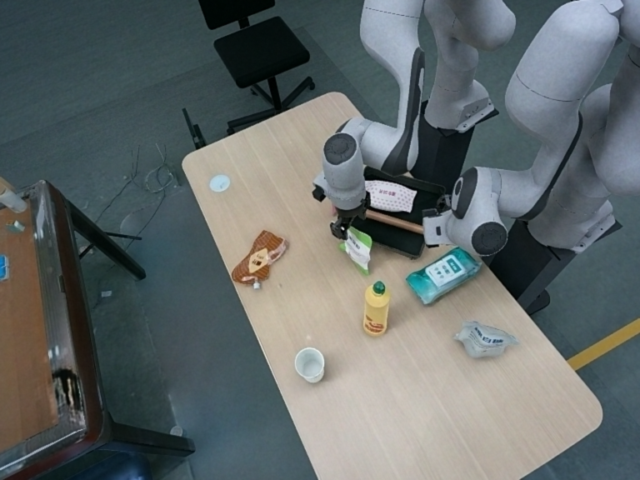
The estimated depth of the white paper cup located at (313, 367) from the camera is 111cm.
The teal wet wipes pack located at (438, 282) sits 114cm from the camera.
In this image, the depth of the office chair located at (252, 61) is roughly 222cm.
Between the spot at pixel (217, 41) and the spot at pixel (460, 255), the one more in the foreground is the spot at pixel (460, 255).
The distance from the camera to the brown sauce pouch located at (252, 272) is 127cm.
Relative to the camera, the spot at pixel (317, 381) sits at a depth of 109cm.
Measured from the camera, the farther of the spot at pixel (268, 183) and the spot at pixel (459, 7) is the spot at pixel (268, 183).
